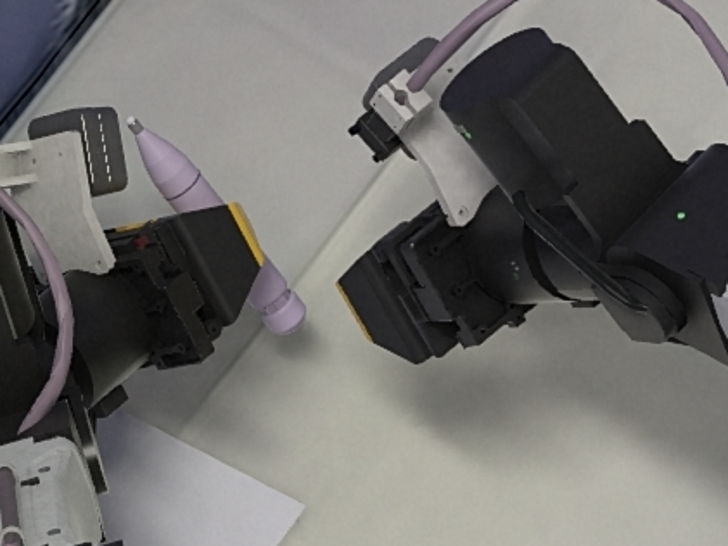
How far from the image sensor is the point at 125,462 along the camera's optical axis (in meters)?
1.924

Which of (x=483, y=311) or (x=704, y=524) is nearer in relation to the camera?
(x=483, y=311)

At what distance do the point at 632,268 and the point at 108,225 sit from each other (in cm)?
47.3

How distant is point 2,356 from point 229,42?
0.388 metres

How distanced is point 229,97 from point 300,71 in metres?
0.041

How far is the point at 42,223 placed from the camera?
5.907 ft

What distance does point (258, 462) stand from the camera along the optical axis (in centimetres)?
192.0

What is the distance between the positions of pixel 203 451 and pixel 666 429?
23.6 cm

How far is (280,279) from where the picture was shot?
6.187 feet

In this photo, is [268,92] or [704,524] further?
[268,92]

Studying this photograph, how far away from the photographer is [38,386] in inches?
67.55

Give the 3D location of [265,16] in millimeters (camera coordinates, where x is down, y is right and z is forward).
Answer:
(-140, -54, 2052)

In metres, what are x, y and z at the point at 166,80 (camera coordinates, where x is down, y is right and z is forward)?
(-0.104, -0.106, 2.039)

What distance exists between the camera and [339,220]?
6.512ft

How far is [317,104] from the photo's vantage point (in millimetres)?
2022

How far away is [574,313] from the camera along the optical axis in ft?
6.377

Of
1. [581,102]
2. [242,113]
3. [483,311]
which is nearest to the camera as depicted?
[581,102]
